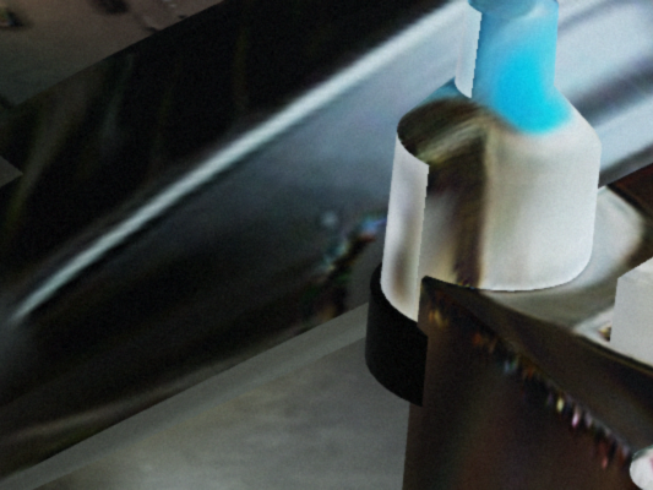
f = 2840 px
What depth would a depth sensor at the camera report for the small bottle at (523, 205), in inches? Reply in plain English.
Roughly 26.5 in from the viewpoint.
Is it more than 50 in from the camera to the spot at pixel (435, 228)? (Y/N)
N
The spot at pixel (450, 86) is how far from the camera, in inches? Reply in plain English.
It's roughly 27.0 in from the lens.
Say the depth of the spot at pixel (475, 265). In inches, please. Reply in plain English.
It's about 26.8 in away.
